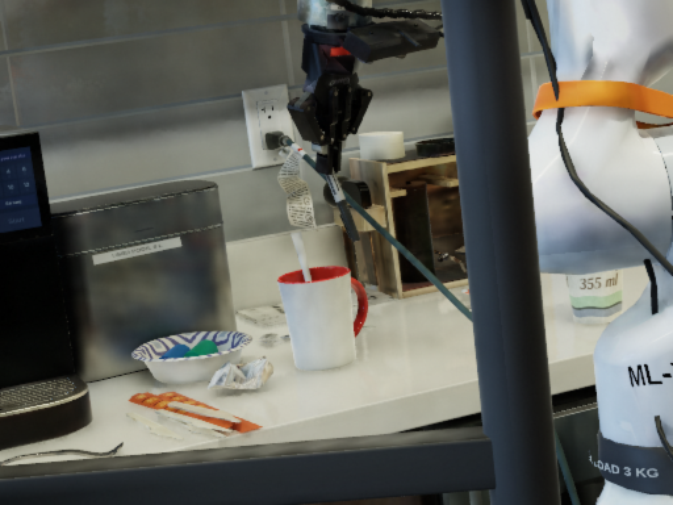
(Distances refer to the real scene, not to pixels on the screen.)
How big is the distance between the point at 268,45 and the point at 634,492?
1176mm

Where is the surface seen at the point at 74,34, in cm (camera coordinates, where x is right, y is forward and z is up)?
(-36.2, 216.3, 30.0)

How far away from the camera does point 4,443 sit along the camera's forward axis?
5.590 ft

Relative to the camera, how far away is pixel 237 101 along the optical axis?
2.266 metres

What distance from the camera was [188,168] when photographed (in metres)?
2.249

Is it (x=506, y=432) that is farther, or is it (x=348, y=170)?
(x=348, y=170)

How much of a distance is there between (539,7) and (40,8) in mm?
784

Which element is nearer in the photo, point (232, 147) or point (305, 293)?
point (305, 293)

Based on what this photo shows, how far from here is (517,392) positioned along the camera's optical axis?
0.818 m

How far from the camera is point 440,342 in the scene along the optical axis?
1960mm

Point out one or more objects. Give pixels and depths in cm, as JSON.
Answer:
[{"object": "crumpled wrapper", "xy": [233, 379], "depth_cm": 182.2}, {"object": "coffee maker drip tray", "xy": [67, 416], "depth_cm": 173.2}]

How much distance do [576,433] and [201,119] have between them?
0.771 meters

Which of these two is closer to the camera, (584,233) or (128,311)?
(584,233)

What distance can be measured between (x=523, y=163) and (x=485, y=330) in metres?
0.089

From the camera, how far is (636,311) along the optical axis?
127.7 centimetres

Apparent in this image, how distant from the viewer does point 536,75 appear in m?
2.454

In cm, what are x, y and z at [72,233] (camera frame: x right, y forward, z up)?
(-32.6, 193.4, 2.4)

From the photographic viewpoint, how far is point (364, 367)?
188.1cm
